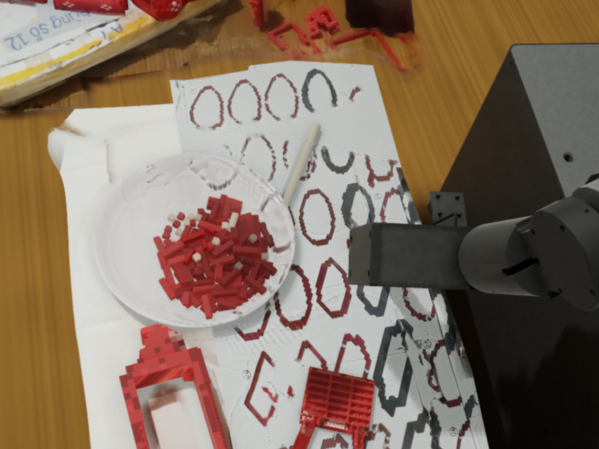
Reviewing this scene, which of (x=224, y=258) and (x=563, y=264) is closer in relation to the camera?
(x=563, y=264)

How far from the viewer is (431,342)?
699 millimetres

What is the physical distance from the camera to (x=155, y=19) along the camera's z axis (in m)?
1.144

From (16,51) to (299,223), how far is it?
0.554m

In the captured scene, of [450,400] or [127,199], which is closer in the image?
[450,400]

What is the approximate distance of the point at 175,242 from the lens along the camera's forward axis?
0.711m

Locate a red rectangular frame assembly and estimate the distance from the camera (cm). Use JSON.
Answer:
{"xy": [170, 358], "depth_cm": 63.4}

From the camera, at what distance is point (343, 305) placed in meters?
0.707

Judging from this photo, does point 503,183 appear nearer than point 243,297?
No

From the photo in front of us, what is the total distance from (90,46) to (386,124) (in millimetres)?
490

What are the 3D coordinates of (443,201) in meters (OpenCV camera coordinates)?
(0.115, -0.019, 0.625)

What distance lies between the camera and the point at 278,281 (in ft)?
2.276

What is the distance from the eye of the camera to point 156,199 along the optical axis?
2.422 ft

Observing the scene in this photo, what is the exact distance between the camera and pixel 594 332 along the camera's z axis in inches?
26.47

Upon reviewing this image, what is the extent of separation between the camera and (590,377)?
683 mm

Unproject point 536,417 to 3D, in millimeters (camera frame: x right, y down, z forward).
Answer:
(239, 194, 788)

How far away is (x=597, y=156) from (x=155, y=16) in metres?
0.671

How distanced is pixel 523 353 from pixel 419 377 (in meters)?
0.181
